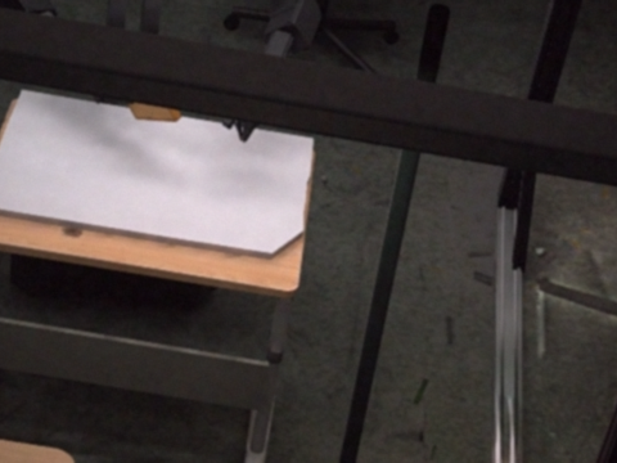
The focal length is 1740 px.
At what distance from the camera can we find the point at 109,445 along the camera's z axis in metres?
4.63

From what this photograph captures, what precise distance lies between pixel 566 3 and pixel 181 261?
165.3 centimetres

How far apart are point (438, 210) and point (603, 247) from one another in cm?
54.2

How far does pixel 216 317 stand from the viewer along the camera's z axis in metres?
5.09

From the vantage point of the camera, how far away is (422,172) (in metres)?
5.81

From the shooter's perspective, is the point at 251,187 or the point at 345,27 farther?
the point at 345,27

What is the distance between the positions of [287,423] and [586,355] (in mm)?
992

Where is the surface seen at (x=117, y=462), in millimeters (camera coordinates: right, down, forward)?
(-502, 607, 4583)

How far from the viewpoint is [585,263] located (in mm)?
5559

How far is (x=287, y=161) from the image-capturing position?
449.7 cm

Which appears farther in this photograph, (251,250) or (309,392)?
(309,392)

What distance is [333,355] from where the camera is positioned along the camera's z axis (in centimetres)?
503.7

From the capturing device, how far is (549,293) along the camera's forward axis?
5409mm

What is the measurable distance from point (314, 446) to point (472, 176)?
4.726ft

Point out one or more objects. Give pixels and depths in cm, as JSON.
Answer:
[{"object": "white board", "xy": [142, 189], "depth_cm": 431.3}]

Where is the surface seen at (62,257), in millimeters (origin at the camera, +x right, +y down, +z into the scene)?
(-582, 62, 4118)

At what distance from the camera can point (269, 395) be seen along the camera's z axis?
14.415 ft

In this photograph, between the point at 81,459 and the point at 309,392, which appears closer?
the point at 81,459
